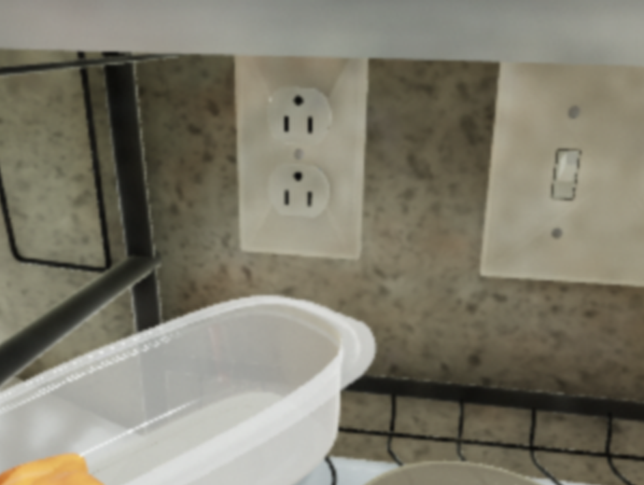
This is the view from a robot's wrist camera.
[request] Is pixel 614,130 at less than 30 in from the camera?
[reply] Yes
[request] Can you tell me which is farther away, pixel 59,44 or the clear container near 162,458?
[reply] The clear container near 162,458
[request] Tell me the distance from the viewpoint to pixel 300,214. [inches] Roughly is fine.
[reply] Around 14 in
